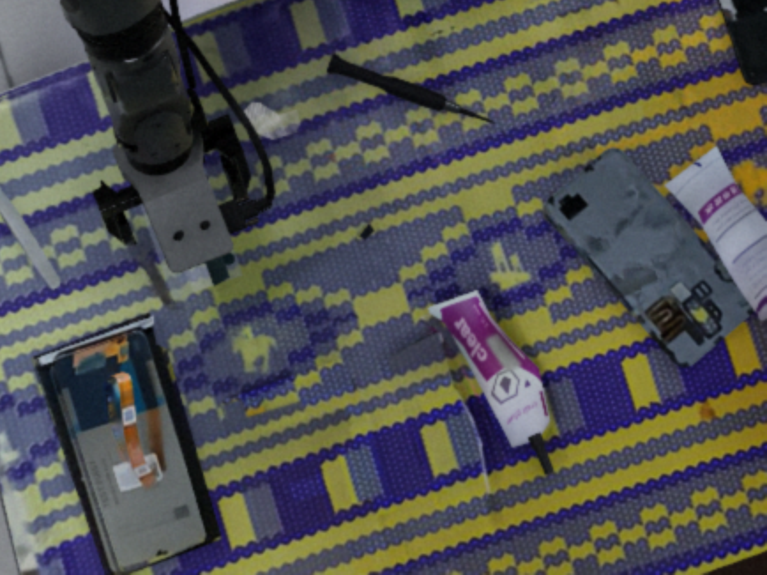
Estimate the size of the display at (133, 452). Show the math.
True span ≈ 16.5 cm
Opposite edges: (99, 345), (167, 557)
Span in the image = √((167 − 99)² + (557 − 345)²) = 223 px
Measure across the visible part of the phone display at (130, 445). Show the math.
True span ≈ 9.4 cm
Opposite edges: (69, 467), (188, 426)
Span in the image = √((188 − 69)² + (467 − 426)²) = 126 px
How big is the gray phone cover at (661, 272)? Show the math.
True span ≈ 16.1 cm
Opposite edges: (576, 175), (721, 339)
Span in the image = √((721 − 576)² + (339 − 175)²) = 219 px
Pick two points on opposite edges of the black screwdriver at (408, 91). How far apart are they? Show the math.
True span ≈ 13.0 cm
Opposite edges: (329, 62), (493, 123)
Span in the image = √((493 − 329)² + (123 − 62)²) = 175 px
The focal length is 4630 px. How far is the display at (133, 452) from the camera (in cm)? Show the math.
Depth = focal length × true span ÷ span in the image = 4630 × 16.5 ÷ 223 = 342.6 cm
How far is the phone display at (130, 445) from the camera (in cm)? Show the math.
Depth = focal length × true span ÷ span in the image = 4630 × 9.4 ÷ 126 = 345.4 cm
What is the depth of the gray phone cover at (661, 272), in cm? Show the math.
Depth = focal length × true span ÷ span in the image = 4630 × 16.1 ÷ 219 = 340.4 cm
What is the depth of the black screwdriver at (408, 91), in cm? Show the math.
Depth = focal length × true span ÷ span in the image = 4630 × 13.0 ÷ 175 = 343.9 cm
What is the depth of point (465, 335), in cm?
341.9
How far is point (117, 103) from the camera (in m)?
3.247
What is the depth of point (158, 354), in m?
3.445
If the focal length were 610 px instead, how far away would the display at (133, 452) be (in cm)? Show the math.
Depth = focal length × true span ÷ span in the image = 610 × 16.5 ÷ 223 = 45.1 cm
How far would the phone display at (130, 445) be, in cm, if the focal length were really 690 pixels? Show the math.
Depth = focal length × true span ÷ span in the image = 690 × 9.4 ÷ 126 = 51.5 cm
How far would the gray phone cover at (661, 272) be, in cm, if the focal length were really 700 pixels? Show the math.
Depth = focal length × true span ÷ span in the image = 700 × 16.1 ÷ 219 = 51.5 cm
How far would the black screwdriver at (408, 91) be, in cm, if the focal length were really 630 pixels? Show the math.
Depth = focal length × true span ÷ span in the image = 630 × 13.0 ÷ 175 = 46.8 cm
